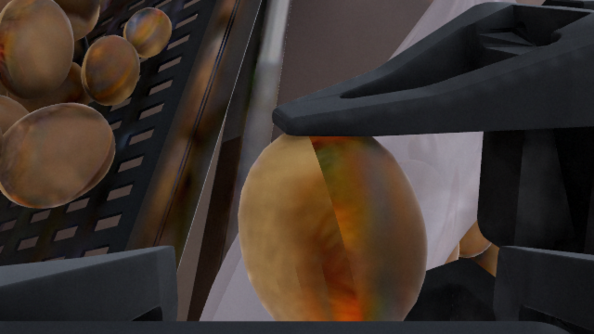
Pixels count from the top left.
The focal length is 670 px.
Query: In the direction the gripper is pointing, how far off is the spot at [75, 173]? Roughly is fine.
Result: 19 cm
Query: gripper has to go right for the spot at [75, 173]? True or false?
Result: false
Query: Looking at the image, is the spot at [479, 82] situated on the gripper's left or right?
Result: right
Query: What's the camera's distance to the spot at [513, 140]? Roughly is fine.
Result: 19 cm
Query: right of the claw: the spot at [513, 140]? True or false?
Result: true
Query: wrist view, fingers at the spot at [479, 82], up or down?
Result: up
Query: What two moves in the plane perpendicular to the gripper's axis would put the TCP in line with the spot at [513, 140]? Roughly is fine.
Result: 5 cm right, 1 cm up
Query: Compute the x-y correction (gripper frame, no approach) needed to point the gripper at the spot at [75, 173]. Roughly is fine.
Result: 12 cm left, 4 cm down
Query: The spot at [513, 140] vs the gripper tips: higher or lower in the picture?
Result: higher
